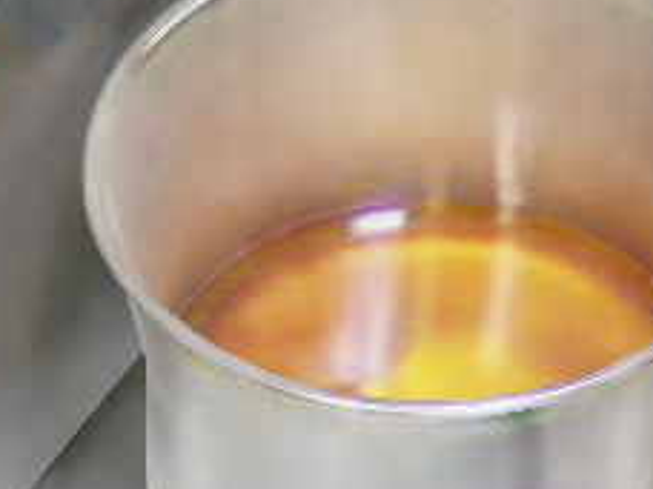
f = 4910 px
depth to the steel pot located at <476, 430> ... 37.0 inches
distance between the steel pot located at <476, 430> and the spot at pixel <617, 221> ... 4.9 inches
the spot at pixel <605, 115> camera range ... 40.8 inches
